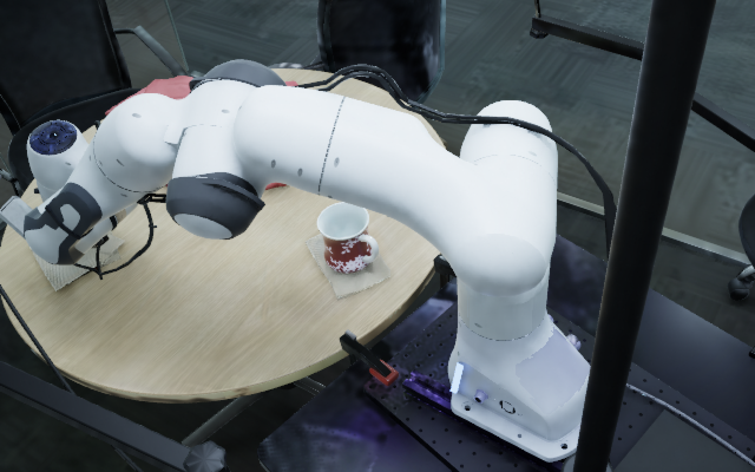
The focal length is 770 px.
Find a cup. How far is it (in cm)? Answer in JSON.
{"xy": [345, 234], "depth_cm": 142.4}
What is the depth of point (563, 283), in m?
1.243
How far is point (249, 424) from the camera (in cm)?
202.8
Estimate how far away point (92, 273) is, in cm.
146.1
